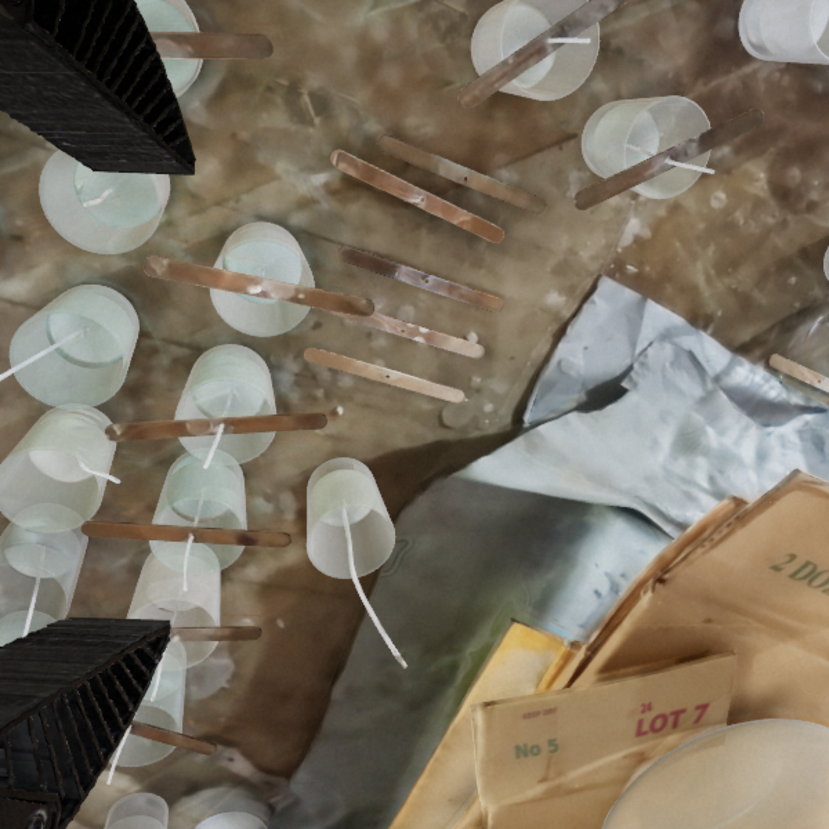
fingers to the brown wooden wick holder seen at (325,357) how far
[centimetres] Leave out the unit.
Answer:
28.5
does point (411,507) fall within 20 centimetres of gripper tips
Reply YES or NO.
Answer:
NO
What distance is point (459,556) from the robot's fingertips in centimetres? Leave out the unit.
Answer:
37.5
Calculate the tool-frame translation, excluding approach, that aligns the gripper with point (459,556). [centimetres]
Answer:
5.4 to the right and 10.6 down
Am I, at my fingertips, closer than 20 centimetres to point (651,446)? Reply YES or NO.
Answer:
NO
